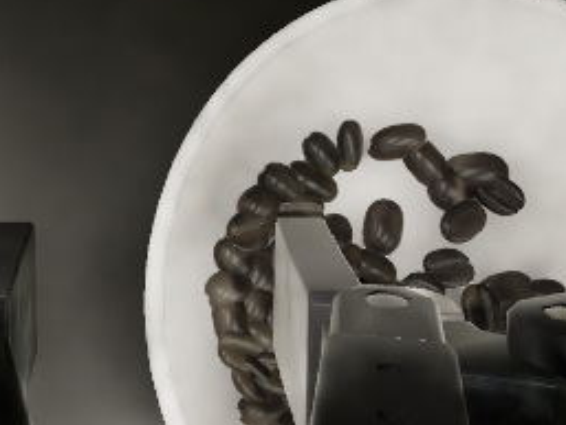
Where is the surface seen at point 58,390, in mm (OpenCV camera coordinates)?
(-47, 37, 215)

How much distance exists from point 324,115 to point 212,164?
0.107ft

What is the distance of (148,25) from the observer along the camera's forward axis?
227 mm

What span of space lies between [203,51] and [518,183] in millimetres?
75

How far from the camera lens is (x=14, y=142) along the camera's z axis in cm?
21.7

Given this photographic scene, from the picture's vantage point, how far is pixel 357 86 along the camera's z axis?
223mm

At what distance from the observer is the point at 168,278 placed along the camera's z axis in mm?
196

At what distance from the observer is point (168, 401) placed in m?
0.170

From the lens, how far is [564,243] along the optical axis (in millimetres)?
238

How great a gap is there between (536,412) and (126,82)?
0.443 ft

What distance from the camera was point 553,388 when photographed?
11.3cm

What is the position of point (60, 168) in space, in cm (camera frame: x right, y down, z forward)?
(-4.8, -0.9, 21.9)

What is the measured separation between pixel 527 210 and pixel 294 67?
6.9cm

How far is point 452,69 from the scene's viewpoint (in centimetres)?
22.1
